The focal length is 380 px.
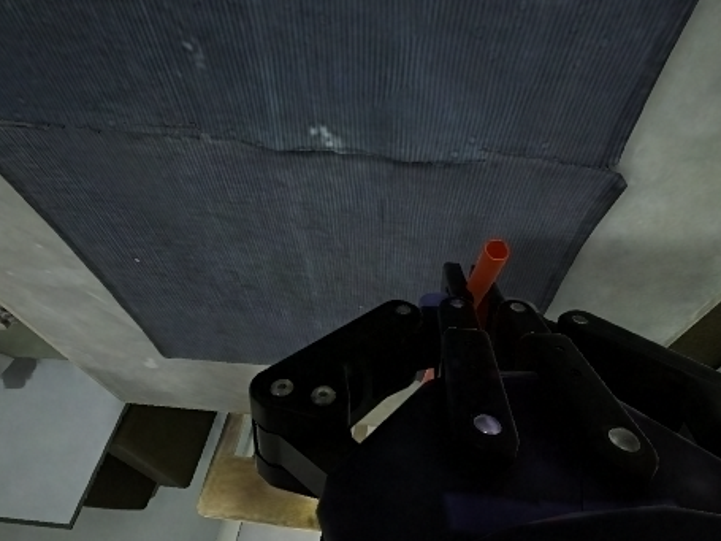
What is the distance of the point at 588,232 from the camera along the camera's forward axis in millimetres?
272

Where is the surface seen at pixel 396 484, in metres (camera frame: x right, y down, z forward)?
(0.007, 0.038, 0.068)

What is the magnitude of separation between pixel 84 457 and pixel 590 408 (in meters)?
1.748

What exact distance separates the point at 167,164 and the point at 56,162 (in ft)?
0.281

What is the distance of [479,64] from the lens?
0.198 meters

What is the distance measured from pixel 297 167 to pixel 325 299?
153mm

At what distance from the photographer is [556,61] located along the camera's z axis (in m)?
0.191

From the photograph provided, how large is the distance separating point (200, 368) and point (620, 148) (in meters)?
0.550

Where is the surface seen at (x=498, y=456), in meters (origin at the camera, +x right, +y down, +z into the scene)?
(0.025, 0.033, 0.066)

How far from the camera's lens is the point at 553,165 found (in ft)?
0.760

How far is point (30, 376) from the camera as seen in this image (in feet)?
5.137

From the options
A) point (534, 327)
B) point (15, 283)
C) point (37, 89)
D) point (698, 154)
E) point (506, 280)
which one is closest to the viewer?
point (534, 327)

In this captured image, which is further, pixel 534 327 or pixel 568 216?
pixel 568 216

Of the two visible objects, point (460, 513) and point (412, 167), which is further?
point (412, 167)

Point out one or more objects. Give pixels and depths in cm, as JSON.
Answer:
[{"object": "straw", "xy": [479, 281], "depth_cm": 12.8}]

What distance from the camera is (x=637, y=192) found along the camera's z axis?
0.801 ft

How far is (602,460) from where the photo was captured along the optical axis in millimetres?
66

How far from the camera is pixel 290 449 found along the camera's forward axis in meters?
0.083
